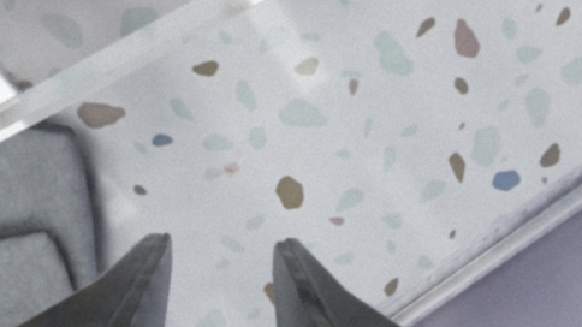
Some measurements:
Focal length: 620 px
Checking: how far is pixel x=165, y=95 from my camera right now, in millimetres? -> 295
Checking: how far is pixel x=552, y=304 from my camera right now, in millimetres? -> 366
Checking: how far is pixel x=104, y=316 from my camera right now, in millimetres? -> 87
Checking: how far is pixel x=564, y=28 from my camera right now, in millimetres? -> 325
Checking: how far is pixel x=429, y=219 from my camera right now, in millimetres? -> 342
